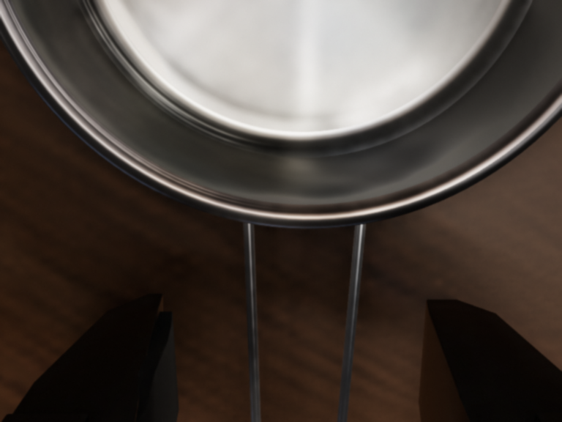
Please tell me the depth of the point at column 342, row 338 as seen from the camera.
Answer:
0.147 m.
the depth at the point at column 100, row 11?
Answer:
0.125 m.
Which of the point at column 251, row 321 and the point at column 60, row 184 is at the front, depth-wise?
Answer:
The point at column 251, row 321.
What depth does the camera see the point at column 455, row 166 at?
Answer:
0.107 m.
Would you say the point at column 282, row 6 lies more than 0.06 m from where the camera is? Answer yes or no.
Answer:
Yes.
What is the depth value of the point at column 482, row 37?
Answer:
0.127 m.
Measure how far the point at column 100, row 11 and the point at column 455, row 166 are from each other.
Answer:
0.073 m.
